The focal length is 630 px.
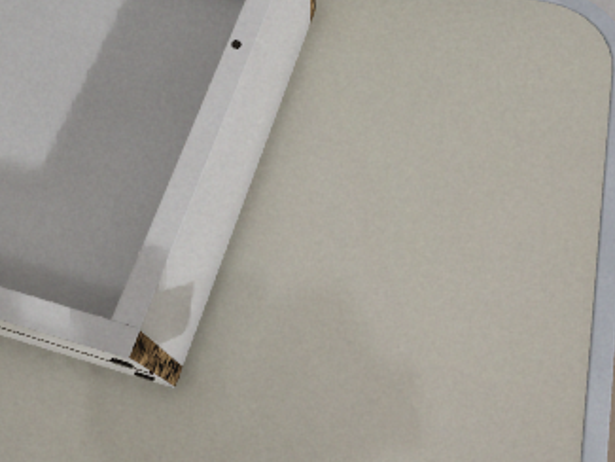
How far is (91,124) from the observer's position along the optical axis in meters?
0.322

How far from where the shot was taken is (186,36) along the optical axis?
0.341m

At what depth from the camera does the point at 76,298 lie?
29.0 cm

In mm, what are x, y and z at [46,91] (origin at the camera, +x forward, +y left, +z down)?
(329, 132, -70)

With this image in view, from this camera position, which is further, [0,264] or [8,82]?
[8,82]

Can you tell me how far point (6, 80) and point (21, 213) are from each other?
0.075m

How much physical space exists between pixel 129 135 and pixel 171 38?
6.0 cm

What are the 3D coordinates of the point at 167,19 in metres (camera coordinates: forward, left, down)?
(0.345, 0.074, -0.112)

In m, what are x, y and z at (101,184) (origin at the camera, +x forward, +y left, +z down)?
(0.310, 0.099, -0.022)

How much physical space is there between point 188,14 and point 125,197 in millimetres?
110

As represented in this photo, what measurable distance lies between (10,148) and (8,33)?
0.224 ft

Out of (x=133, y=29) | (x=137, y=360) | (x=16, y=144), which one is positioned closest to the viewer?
(x=137, y=360)

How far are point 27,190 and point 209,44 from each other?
11.7 centimetres

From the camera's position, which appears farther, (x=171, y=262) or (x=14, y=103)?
(x=14, y=103)

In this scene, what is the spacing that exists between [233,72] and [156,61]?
9.6 centimetres

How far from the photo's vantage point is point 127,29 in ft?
1.124

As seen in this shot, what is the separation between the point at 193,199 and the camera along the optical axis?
23.9 centimetres

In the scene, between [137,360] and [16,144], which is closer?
[137,360]

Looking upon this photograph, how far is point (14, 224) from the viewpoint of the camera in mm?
303

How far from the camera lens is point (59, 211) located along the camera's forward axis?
305 millimetres

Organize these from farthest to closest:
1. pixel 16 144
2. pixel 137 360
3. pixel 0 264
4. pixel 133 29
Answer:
pixel 133 29 > pixel 16 144 > pixel 0 264 > pixel 137 360

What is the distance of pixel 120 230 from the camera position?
0.991 ft

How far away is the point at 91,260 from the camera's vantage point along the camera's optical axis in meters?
0.297
